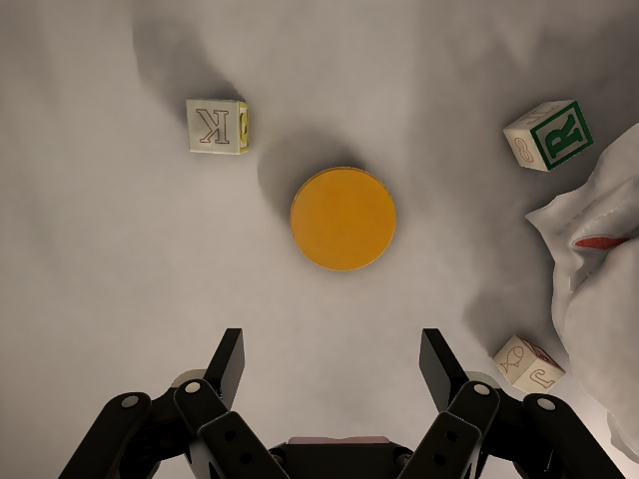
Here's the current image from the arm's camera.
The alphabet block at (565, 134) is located 7.0 inches from the end effector's fingertips.
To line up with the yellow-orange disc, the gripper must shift right.
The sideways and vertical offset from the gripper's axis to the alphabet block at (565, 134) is 5.5 inches to the right and 3.8 inches up.
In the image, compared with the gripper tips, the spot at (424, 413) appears lower.
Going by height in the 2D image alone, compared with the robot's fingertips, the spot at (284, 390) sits lower.
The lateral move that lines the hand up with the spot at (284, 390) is 1.5 inches to the left.
